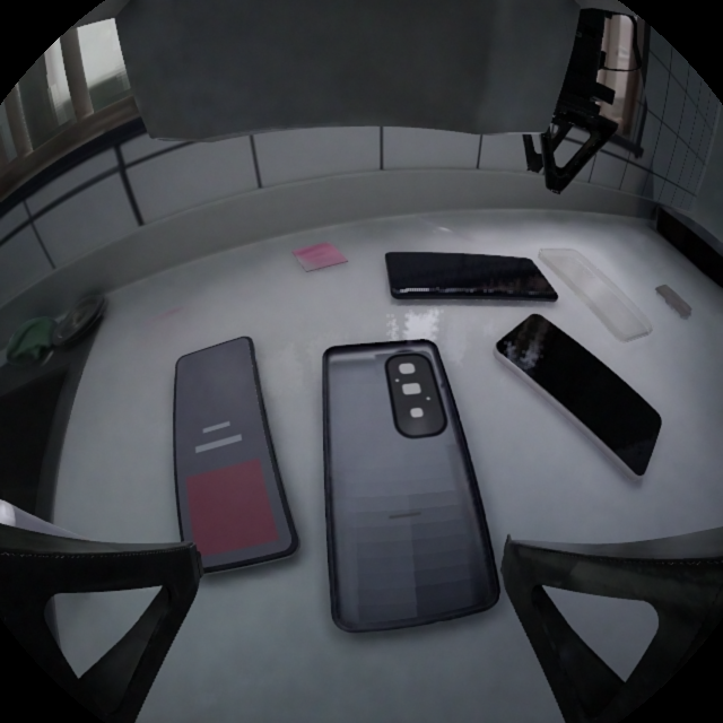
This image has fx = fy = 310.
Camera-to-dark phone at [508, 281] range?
The dark phone at [508, 281] has a depth from the camera of 25.4 cm.

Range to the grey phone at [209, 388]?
The depth at the grey phone at [209, 388] is 18.4 cm.

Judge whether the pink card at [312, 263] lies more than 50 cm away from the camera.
No.

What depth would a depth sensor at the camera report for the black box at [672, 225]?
The camera's distance to the black box at [672, 225] comes out to 40.1 cm.

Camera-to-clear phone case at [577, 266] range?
The camera's distance to the clear phone case at [577, 266] comes out to 29.6 cm.

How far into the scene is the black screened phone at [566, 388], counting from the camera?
As far as I can tell, the black screened phone at [566, 388] is 17.6 cm from the camera.

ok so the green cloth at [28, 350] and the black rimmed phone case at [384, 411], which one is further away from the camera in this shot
As for the green cloth at [28, 350] and the black rimmed phone case at [384, 411], the farther away is the green cloth.

